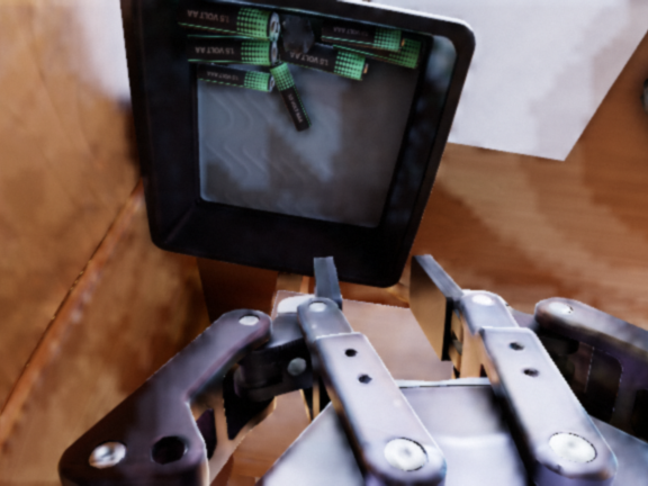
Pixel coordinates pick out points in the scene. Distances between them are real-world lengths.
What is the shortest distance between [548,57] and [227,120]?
19.6 cm

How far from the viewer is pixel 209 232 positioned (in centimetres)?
32.2

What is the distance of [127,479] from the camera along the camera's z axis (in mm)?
68

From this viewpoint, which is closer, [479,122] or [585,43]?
[585,43]

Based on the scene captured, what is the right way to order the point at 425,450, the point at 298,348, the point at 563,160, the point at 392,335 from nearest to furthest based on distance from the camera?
1. the point at 425,450
2. the point at 298,348
3. the point at 392,335
4. the point at 563,160

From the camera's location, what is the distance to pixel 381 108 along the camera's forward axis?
0.934 ft

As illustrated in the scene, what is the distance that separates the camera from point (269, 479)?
7.1cm

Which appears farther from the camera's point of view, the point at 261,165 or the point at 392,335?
the point at 261,165

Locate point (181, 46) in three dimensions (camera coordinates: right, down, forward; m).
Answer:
(-0.084, -0.115, 0.263)

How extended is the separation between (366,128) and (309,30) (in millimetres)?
71

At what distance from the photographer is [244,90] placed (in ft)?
0.936

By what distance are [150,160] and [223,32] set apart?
86mm

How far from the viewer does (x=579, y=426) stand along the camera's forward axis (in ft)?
0.238

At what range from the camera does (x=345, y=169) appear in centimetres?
31.3

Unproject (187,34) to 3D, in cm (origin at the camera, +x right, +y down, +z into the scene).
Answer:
(-7.8, -11.9, 25.5)

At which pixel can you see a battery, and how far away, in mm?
(299, 111), 281 mm

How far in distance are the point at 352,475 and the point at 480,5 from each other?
250mm

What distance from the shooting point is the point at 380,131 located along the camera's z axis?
11.57 inches
